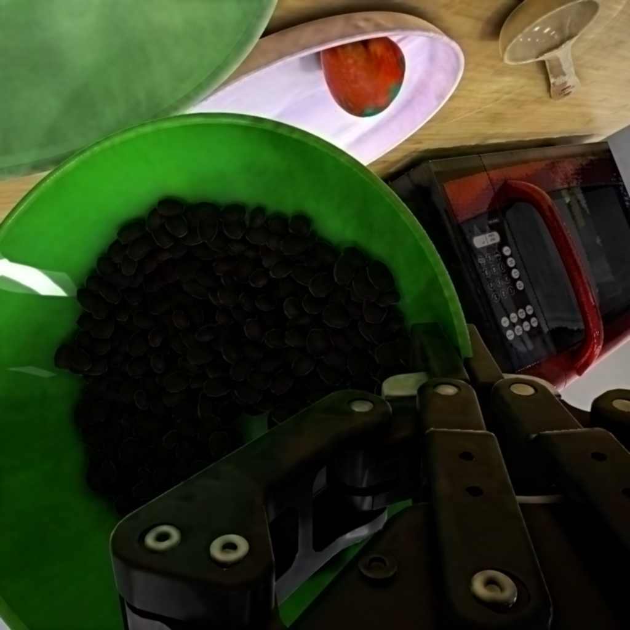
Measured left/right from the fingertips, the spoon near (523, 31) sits 3.6 inches to the right.
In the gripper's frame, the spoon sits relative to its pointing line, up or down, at 3.8 inches up.
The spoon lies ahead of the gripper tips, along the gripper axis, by 10.5 inches.
